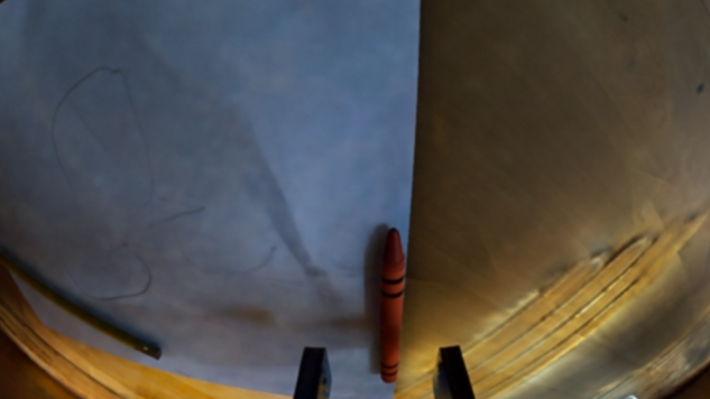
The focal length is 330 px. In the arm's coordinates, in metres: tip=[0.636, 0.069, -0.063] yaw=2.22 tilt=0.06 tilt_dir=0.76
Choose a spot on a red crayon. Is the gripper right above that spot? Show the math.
Red crayon: at (393, 297)
Spot straight below the gripper: (381, 329)
Error right in the picture ≈ 0.003 m
Error up in the picture ≈ 0.020 m
Picture right, in the arm's axes = (cos(yaw), sin(yaw)) = (cos(2.22), sin(2.22)) = (-0.605, 0.797)
Picture up, in the arm's axes = (-sin(yaw), cos(yaw)) = (-0.797, -0.605)
Move = error right × picture right + error up × picture up = 0.003 × (-0.605, 0.797) + 0.020 × (-0.797, -0.605) = (-0.018, -0.010) m
Goal = tip + move = (0.636, 0.069) + (-0.018, -0.010) = (0.618, 0.059) m
Distance to move = √((-0.018)² + (-0.010)²) = 0.021 m
Lined up (within 0.02 m)? 0.021 ≥ 0.02, so no
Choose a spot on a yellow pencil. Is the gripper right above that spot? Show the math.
Yellow pencil: at (85, 314)
Spot straight below the gripper: (381, 329)
Error right in the picture ≈ -0.167 m
Error up in the picture ≈ -0.024 m, after correcting for the viewing angle (in raw pixels, the point is above the landing spot)
Picture right, in the arm's axes = (cos(yaw), sin(yaw)) = (cos(2.22), sin(2.22)) = (-0.605, 0.797)
Picture up, in the arm's axes = (-sin(yaw), cos(yaw)) = (-0.797, -0.605)
Move = error right × picture right + error up × picture up = -0.167 × (-0.605, 0.797) + (-0.024) × (-0.797, -0.605) = (0.120, -0.119) m
Goal = tip + move = (0.636, 0.069) + (0.120, -0.119) = (0.756, -0.050) m
Distance to move = √(0.120² + (-0.119)²) = 0.169 m
Lined up (within 0.02 m)? 0.169 ≥ 0.02, so no
